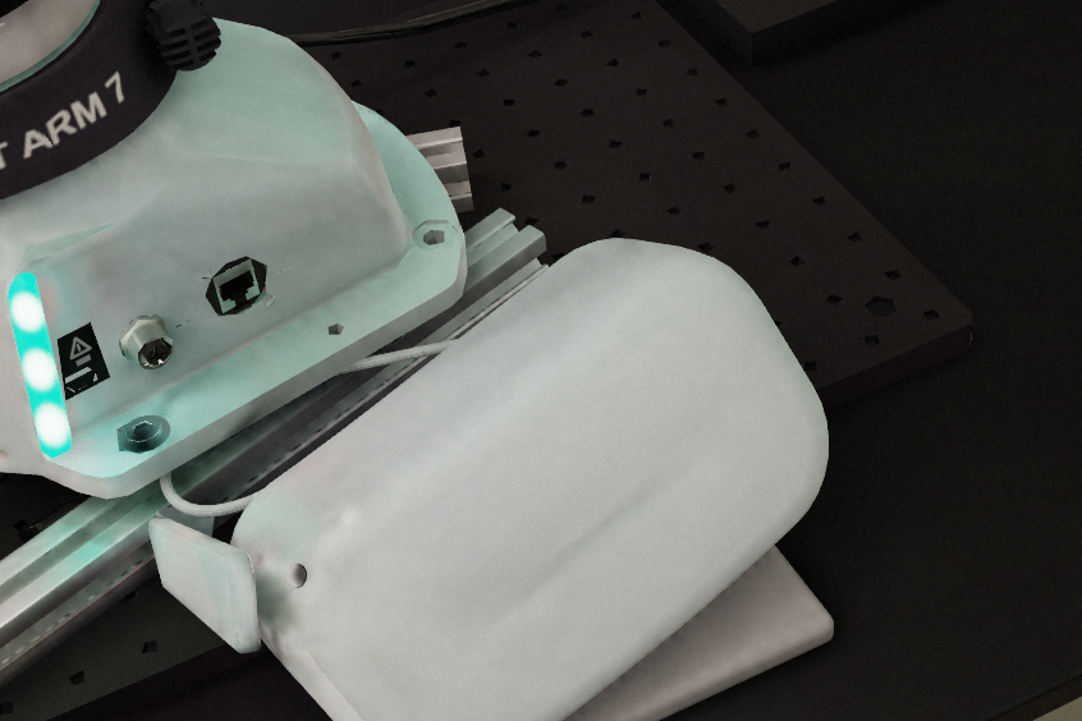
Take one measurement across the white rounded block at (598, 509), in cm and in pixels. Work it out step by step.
Actual size ≈ 17.9 cm
Edges: (308, 691), (808, 378)
Size in the image = √((808 − 308)² + (691 − 378)²) = 590 px
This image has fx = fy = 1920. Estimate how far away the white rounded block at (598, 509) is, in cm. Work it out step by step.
Depth = focal length × actual size / size in the image = 1920 × 17.9 / 590 = 58.3 cm
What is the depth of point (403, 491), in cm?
54.8
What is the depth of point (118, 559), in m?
0.646
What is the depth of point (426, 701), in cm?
55.7
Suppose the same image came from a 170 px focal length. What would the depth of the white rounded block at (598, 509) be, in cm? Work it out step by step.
Depth = focal length × actual size / size in the image = 170 × 17.9 / 590 = 5.2 cm
